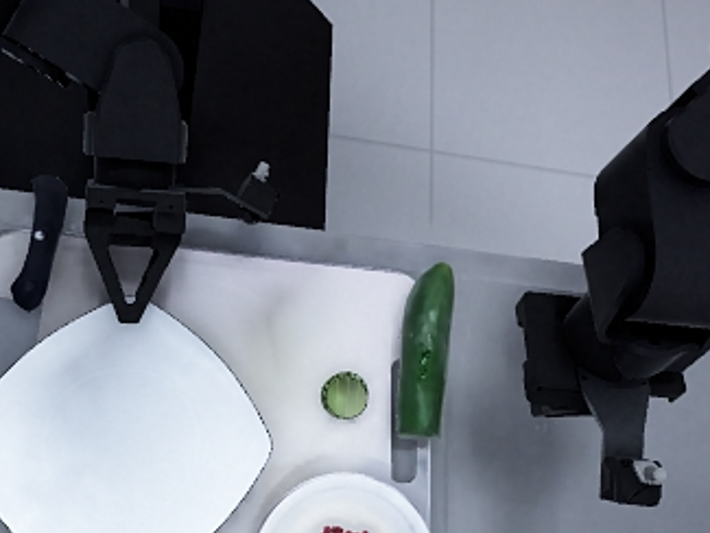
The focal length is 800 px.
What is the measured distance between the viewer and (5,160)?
4.015ft

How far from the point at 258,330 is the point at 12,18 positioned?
0.289 m

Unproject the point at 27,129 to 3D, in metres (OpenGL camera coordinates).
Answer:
(-0.500, 0.206, -1.248)

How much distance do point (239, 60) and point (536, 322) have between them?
39.71 inches

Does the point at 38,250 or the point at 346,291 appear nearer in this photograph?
the point at 38,250

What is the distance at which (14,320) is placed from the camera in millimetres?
620

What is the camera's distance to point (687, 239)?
16.15 inches

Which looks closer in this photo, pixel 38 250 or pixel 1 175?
pixel 38 250

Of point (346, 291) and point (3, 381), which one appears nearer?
point (3, 381)

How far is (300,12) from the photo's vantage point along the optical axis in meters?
1.443

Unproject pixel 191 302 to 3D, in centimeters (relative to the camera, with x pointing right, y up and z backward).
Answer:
(-13.5, -3.1, -66.2)

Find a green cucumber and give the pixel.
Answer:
(427,293)

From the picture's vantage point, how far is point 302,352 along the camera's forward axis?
26.42 inches

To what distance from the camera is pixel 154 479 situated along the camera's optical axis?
588mm

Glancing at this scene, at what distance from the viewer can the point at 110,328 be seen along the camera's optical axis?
0.599 metres

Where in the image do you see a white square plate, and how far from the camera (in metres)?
[79,483], 0.572 metres

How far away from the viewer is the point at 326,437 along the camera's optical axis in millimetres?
652

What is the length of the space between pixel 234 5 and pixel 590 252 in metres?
1.107

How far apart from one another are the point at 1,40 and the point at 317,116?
33.78 inches
